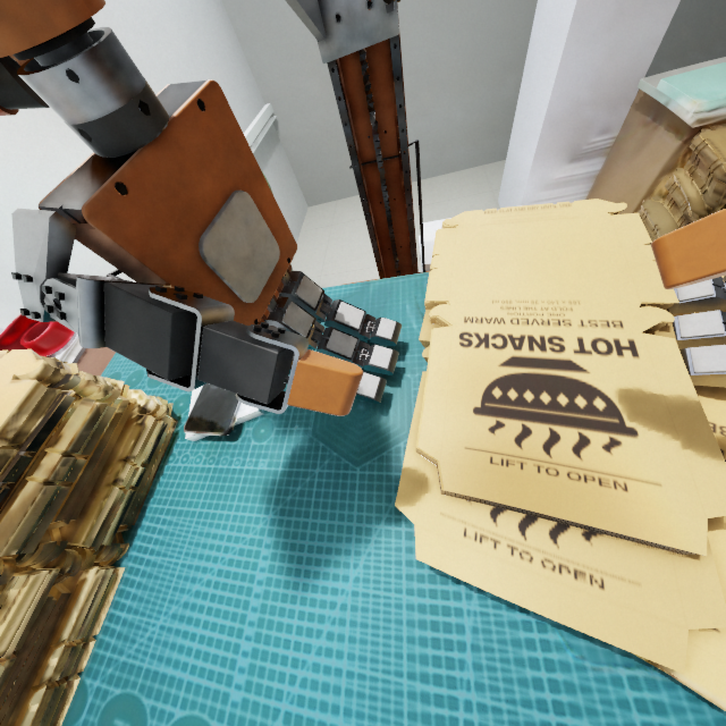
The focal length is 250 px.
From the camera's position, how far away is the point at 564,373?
22.6 centimetres

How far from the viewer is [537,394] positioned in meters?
0.223

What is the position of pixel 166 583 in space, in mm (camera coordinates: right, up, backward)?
(-216, -243, -274)

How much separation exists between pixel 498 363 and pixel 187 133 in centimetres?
28.6

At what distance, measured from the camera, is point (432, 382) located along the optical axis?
0.253 metres

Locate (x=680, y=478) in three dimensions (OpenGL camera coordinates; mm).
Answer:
(220, -80, -173)

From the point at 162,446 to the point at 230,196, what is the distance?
36.1 centimetres

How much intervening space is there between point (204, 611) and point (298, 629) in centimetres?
10.5

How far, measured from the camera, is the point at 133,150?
4.77 inches

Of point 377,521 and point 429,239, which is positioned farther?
point 429,239

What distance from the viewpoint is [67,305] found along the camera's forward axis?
0.381 ft

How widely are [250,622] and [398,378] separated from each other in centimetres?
29.0

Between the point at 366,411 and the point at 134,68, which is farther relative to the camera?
the point at 366,411

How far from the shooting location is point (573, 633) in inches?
7.36

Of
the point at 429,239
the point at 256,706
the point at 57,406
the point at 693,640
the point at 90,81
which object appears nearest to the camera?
the point at 90,81

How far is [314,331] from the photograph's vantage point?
303mm

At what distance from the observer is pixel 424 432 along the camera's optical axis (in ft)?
0.756

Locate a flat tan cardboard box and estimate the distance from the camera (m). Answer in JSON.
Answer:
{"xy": [583, 433], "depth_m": 0.200}
